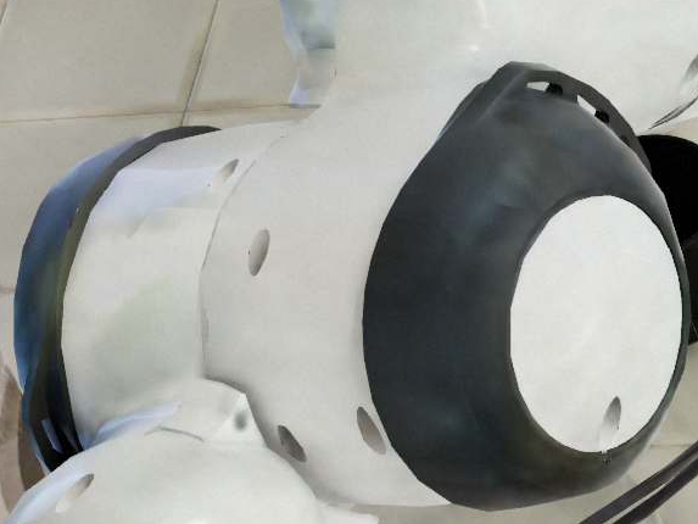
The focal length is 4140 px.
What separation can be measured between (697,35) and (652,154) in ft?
1.841

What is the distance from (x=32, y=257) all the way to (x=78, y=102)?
77.1 cm

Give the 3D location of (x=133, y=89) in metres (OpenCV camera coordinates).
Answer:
(-0.102, -0.082, 1.975)

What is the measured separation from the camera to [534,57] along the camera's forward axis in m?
1.170

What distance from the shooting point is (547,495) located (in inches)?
43.94

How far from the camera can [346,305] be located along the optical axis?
1112 millimetres

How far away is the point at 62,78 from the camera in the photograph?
1.994 m

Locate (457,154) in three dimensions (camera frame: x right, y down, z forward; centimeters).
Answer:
(2.9, -2.9, 111.4)

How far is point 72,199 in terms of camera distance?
1207mm

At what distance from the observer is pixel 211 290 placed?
1146mm

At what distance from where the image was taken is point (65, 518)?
110.9cm

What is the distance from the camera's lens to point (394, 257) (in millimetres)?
1100

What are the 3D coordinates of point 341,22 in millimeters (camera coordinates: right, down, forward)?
(-2, -68, 1179)

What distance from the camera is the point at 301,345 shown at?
112.2 centimetres
